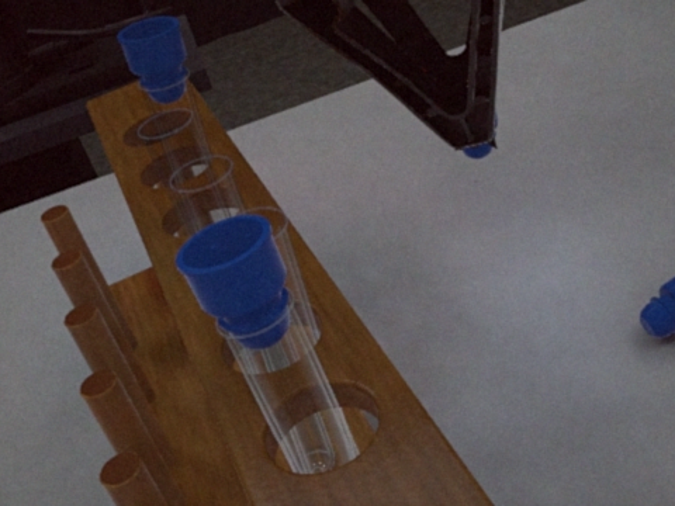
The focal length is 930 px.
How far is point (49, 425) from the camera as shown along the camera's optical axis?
1.039 ft

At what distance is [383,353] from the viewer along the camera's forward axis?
17.8 centimetres

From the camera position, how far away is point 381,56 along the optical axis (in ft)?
0.866

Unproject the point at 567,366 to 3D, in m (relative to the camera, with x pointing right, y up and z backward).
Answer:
(0.068, -0.034, -0.276)

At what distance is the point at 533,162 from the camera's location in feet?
1.209

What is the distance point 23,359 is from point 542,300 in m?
0.193

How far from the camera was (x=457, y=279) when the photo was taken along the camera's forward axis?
322 mm

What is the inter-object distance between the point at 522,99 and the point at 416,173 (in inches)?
2.60

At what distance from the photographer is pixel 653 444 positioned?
246 mm

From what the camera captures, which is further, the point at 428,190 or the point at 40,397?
the point at 428,190

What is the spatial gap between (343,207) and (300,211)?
0.019 metres

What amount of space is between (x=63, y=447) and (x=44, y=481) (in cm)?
1.4

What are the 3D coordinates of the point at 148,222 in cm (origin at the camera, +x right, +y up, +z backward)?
(-4.9, 0.8, -24.1)

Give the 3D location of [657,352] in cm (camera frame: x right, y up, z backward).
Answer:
(9.4, -2.9, -27.1)

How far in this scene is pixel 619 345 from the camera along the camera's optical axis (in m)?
0.277

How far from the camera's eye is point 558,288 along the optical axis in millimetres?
305

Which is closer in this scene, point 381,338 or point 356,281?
point 381,338

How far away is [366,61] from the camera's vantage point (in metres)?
0.269

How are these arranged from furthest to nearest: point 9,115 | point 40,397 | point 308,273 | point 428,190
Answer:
point 9,115 > point 428,190 > point 40,397 > point 308,273

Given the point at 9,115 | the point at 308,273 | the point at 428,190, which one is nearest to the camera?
the point at 308,273

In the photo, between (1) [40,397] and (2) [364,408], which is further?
(1) [40,397]

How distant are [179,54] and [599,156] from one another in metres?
0.185
